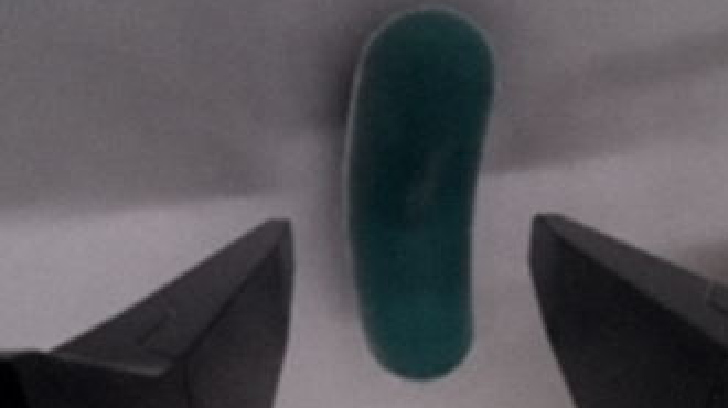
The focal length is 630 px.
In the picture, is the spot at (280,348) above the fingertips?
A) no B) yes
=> A) no
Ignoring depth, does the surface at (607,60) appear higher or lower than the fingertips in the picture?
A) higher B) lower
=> A) higher
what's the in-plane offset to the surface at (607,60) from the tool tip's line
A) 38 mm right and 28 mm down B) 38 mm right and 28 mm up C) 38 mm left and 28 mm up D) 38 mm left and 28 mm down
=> B) 38 mm right and 28 mm up
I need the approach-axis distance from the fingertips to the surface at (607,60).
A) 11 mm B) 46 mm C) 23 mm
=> C) 23 mm
